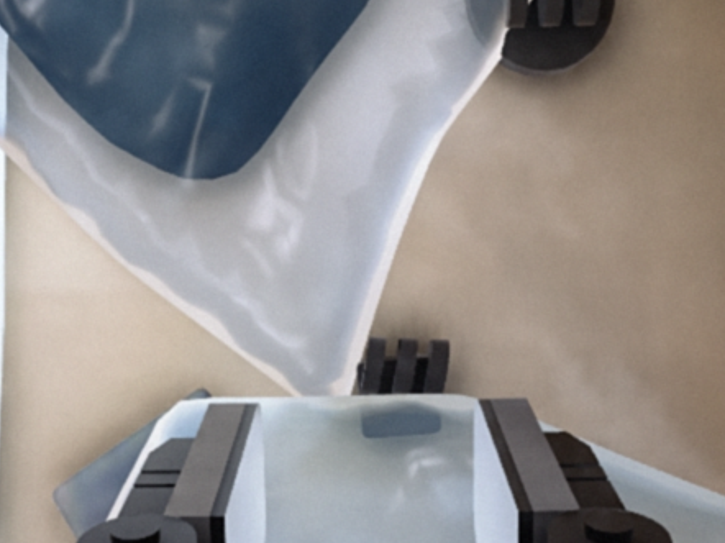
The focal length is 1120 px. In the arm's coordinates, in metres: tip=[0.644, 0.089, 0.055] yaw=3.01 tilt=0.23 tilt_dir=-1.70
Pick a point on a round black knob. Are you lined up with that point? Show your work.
Round black knob: at (568, 35)
Spot straight below the gripper: (368, 478)
Error right in the picture ≈ 0.036 m
Error up in the picture ≈ 0.067 m
Picture right, in the arm's axes = (cos(yaw), sin(yaw)) = (cos(3.01), sin(3.01)) = (-0.991, 0.131)
Picture up, in the arm's axes = (-sin(yaw), cos(yaw)) = (-0.131, -0.991)
Move = error right × picture right + error up × picture up = 0.036 × (-0.991, 0.131) + 0.067 × (-0.131, -0.991) = (-0.044, -0.062) m
Target = tip + move = (0.644, 0.089) + (-0.044, -0.062) = (0.600, 0.027) m
Length of the move = √((-0.044)² + (-0.062)²) = 0.076 m
Lined up (within 0.02 m)? 0.076 ≥ 0.02, so no
